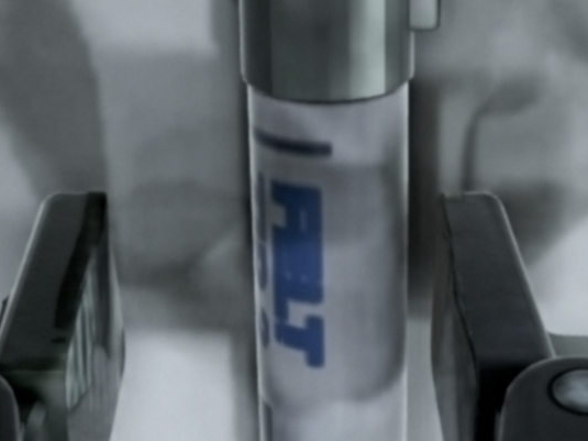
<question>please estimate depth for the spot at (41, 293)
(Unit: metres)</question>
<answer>Approx. 0.11 metres.</answer>
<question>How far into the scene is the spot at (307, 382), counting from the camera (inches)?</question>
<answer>Approx. 5 inches.</answer>
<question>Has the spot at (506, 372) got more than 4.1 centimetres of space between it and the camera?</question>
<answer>Yes.</answer>
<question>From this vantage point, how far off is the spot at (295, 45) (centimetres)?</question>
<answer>Approx. 12 centimetres.</answer>
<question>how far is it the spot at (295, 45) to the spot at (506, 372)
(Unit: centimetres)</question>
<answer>Approx. 4 centimetres.</answer>
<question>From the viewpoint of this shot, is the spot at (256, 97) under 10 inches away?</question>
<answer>Yes.</answer>
